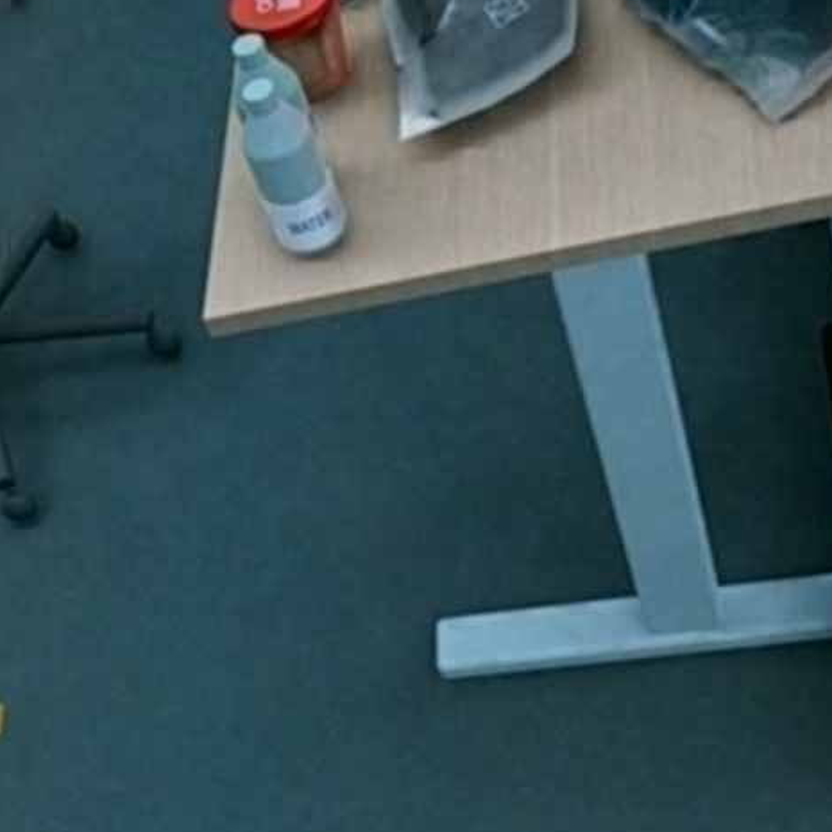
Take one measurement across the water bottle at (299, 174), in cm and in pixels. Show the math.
Physical span ≈ 6.0 cm
Edge pixels: (259, 191), (326, 164)
Span in pixels = √((326 - 259)² + (191 - 164)²) = 72 px
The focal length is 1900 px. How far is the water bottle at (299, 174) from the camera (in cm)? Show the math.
Depth = focal length × physical span / span in pixels = 1900 × 6.0 / 72 = 158.3 cm
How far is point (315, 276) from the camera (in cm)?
162.3
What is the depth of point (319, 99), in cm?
175.7
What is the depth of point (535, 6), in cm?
167.6
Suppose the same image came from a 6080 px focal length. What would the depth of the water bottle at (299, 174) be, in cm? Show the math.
Depth = focal length × physical span / span in pixels = 6080 × 6.0 / 72 = 506.7 cm
